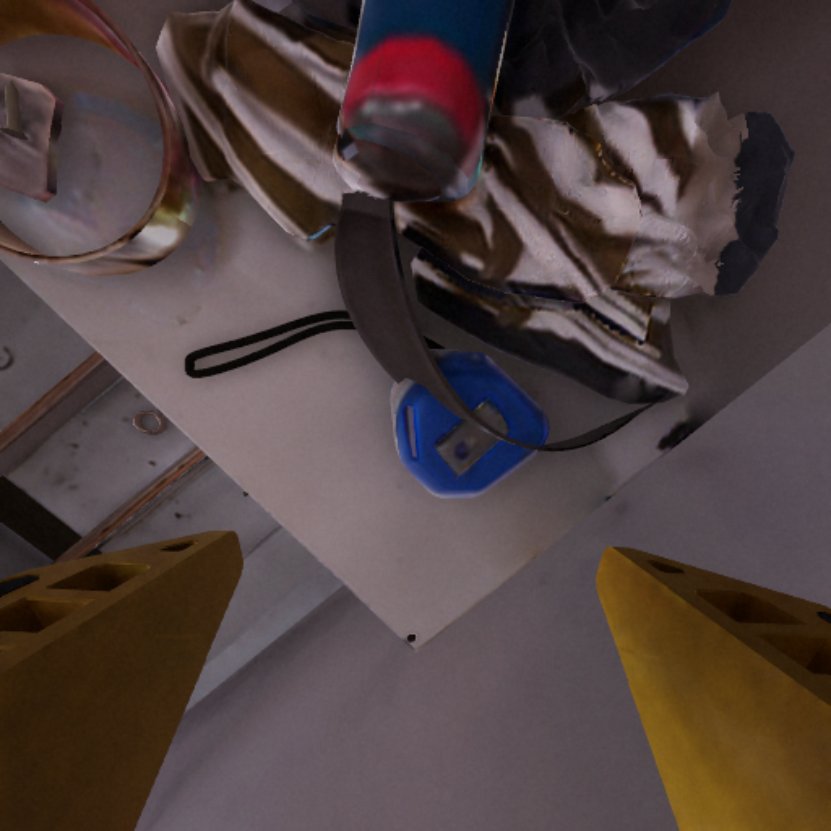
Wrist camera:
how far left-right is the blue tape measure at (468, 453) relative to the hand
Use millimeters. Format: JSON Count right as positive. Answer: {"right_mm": 20}
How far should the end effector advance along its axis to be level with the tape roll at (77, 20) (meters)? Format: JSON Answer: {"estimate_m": 0.092}
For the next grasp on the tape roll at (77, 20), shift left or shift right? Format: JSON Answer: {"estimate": "left"}
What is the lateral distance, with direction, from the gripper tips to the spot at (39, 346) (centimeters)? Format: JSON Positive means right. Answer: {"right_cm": -34.5}
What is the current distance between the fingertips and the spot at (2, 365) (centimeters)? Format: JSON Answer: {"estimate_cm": 44.0}
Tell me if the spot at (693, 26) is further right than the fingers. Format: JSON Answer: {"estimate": true}
